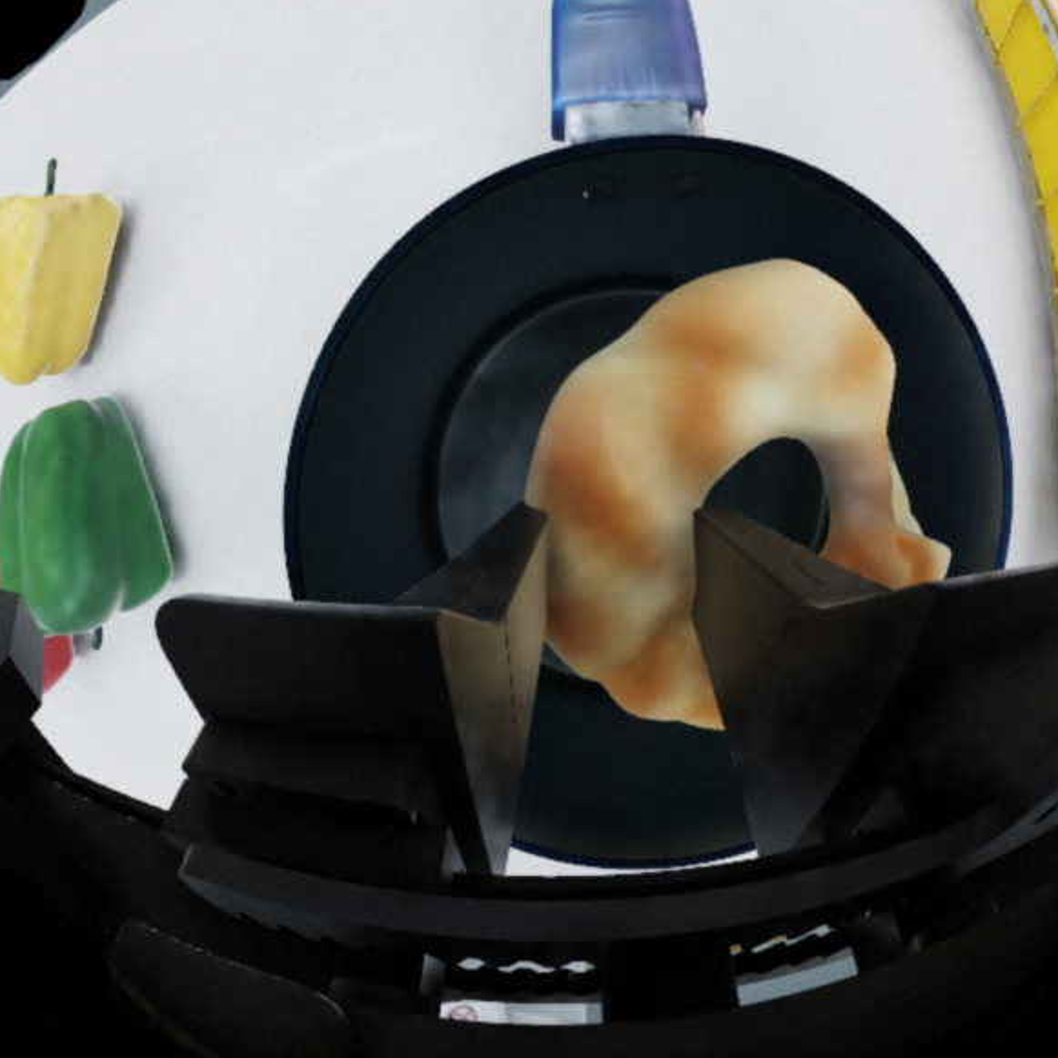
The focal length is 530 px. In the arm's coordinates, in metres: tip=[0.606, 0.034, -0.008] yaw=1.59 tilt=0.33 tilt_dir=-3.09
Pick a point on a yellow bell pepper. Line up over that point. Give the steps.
Yellow bell pepper: pixel (40, 250)
Where the gripper would land: (586, 477)
Offset right in the picture ≈ -0.209 m
Offset up in the picture ≈ 0.098 m
Picture right, in the arm's axes = (cos(yaw), sin(yaw)) = (cos(1.59), sin(1.59)) = (-0.019, 1.000)
Picture up, in the arm's axes = (-sin(yaw), cos(yaw)) = (-1.000, -0.019)
Move = offset right × picture right + offset up × picture up = -0.209 × (-0.019, 1.000) + 0.098 × (-1.000, -0.019) = (-0.094, -0.211) m
New position = tip + move = (0.606, 0.034) + (-0.094, -0.211) = (0.512, -0.177) m
Length of the move = √((-0.094)² + (-0.211)²) = 0.231 m
Lined up to begin with (within 0.02 m)? 0.231 ≥ 0.02, so no
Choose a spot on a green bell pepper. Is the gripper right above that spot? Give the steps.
Green bell pepper: pixel (81, 459)
Where the gripper would land: (586, 477)
Offset right in the picture ≈ -0.185 m
Offset up in the picture ≈ 0.014 m
Picture right, in the arm's axes = (cos(yaw), sin(yaw)) = (cos(1.59), sin(1.59)) = (-0.019, 1.000)
Picture up, in the arm's axes = (-sin(yaw), cos(yaw)) = (-1.000, -0.019)
Move = offset right × picture right + offset up × picture up = -0.185 × (-0.019, 1.000) + 0.014 × (-1.000, -0.019) = (-0.010, -0.185) m
New position = tip + move = (0.606, 0.034) + (-0.010, -0.185) = (0.596, -0.151) m
Length of the move = √((-0.010)² + (-0.185)²) = 0.185 m
Lined up (within 0.02 m)? 0.185 ≥ 0.02, so no
